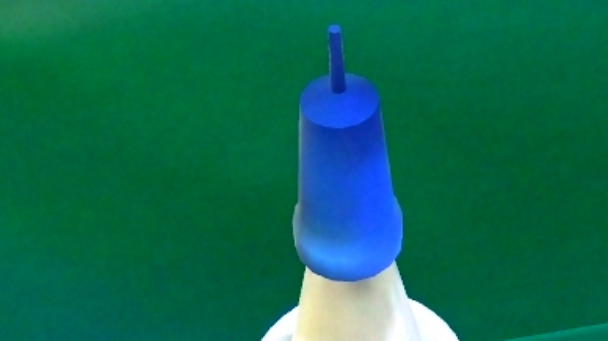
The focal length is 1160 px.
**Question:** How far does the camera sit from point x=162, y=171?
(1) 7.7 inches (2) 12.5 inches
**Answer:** 2

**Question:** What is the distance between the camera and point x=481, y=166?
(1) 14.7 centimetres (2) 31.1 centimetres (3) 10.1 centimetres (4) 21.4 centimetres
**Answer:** 2

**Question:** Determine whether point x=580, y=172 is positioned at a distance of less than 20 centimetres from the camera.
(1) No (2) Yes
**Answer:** 1

